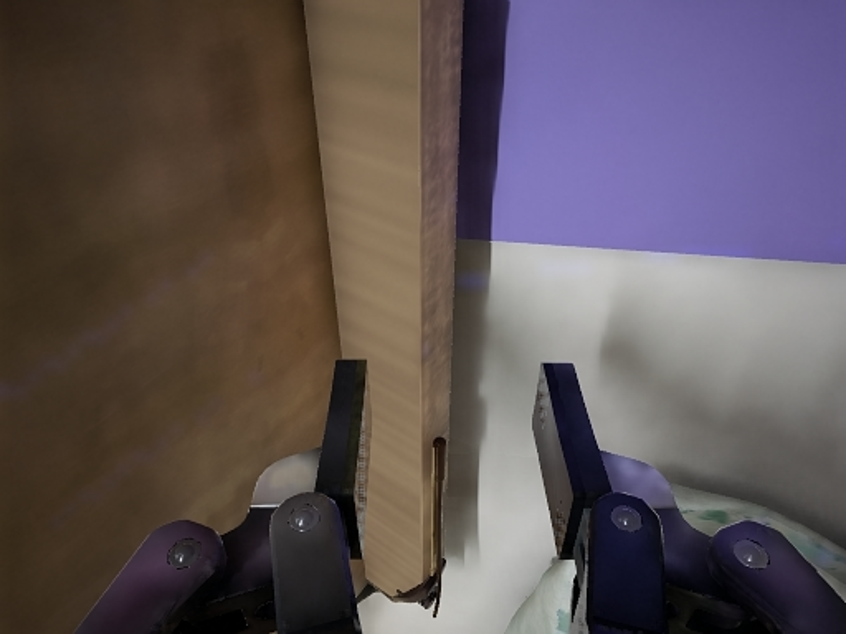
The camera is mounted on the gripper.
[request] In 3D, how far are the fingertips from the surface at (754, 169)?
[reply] 4.0 inches.
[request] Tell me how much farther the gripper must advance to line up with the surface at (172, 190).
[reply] 0.6 inches.
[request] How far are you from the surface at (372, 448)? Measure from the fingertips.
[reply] 3.6 inches.
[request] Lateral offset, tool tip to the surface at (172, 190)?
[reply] 2.4 inches to the left.
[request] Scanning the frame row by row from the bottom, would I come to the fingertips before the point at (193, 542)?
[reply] No.
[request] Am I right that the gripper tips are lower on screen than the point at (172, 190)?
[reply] Yes.
